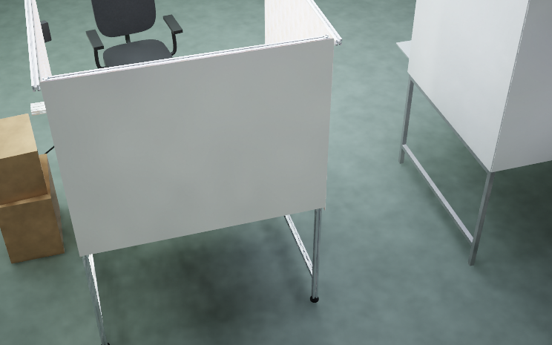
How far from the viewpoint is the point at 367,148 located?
554.6cm

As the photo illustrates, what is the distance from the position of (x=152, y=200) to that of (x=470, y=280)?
6.695 feet

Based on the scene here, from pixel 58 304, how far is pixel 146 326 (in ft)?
1.812

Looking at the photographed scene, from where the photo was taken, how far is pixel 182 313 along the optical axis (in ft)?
14.208

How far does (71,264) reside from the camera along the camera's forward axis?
463.4 centimetres

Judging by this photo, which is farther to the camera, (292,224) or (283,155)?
(292,224)

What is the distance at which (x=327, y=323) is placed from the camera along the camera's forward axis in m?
4.274

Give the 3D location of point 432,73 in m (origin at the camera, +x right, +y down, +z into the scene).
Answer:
(0.950, -0.597, 4.604)

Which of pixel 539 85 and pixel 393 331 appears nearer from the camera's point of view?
pixel 539 85

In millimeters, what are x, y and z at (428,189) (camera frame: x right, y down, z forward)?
(1038, 116, 5179)

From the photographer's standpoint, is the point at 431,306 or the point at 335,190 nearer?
the point at 431,306

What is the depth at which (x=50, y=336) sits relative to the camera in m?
4.204

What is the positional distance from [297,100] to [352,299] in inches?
57.37

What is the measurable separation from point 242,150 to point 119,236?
2.396 feet

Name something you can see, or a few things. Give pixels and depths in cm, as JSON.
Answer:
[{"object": "cardboard cartons", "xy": [34, 189], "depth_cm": 439.9}]

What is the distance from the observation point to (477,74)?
160.85 inches

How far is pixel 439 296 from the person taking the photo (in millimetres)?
4427

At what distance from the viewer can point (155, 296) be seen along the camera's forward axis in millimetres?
4431
